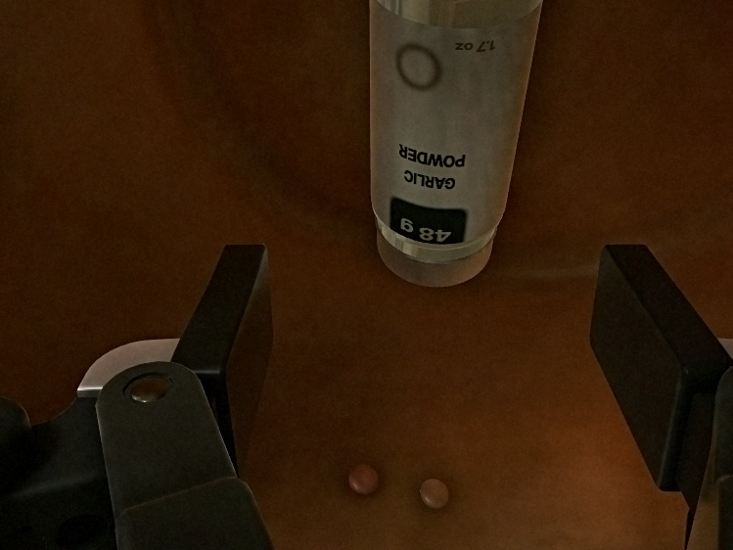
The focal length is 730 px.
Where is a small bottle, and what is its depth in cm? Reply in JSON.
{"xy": [433, 49], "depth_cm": 17.1}
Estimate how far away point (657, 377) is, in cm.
10.0
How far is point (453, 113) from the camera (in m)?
0.18
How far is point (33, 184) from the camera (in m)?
0.15
